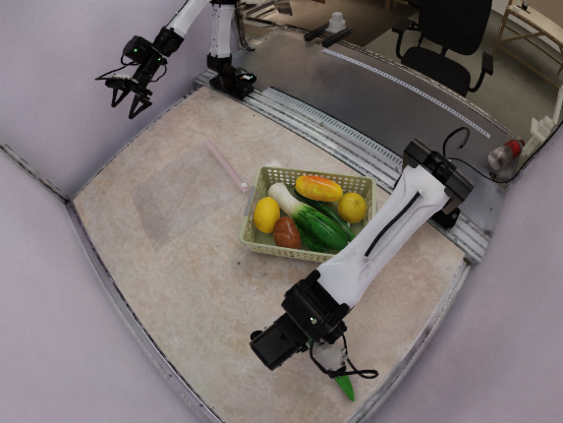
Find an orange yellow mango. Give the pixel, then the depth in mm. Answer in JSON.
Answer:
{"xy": [304, 184], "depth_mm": 635}

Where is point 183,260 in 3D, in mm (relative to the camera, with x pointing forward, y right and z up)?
(657, -255, -127)

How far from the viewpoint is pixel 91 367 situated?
1.106 feet

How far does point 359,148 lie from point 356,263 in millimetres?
575

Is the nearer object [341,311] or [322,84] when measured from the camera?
[341,311]

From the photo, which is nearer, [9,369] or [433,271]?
[9,369]

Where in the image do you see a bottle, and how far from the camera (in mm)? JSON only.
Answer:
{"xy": [510, 151], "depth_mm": 651}

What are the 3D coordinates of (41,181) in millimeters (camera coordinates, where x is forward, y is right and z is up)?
(690, -865, 115)

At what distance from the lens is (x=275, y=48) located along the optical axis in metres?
1.07

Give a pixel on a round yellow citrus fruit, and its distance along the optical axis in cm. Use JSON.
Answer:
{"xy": [353, 211], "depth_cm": 61.5}

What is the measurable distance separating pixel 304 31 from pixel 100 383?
60.23 inches

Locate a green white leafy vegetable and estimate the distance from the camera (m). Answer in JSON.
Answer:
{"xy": [311, 221], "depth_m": 0.596}

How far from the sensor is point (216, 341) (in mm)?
557

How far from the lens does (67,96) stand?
0.64 m

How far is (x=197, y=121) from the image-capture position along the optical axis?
2.926 feet

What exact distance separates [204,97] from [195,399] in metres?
1.01

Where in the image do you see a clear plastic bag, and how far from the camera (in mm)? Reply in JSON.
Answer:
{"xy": [187, 204], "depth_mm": 709}

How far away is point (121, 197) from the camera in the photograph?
772 mm

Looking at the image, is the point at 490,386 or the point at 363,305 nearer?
the point at 490,386

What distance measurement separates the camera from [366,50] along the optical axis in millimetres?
1038

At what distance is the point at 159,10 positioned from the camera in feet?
2.30

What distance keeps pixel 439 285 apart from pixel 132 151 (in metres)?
1.07
